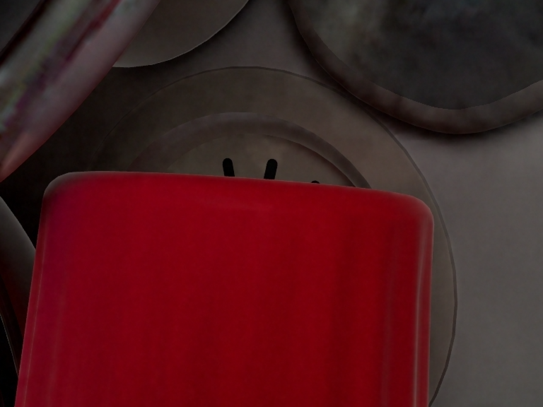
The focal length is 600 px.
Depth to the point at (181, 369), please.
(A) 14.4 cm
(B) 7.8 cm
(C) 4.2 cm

(B)

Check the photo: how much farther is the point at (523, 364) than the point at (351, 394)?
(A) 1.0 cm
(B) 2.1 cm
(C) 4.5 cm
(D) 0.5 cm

(C)

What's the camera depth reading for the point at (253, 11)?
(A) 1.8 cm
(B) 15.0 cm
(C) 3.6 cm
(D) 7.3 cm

(B)

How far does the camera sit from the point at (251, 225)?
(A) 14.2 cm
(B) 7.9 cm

(B)

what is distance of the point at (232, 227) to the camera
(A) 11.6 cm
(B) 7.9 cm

(B)

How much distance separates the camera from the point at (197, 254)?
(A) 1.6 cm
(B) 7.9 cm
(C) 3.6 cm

(B)

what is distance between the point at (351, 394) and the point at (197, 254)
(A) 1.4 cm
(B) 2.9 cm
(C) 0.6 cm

(B)

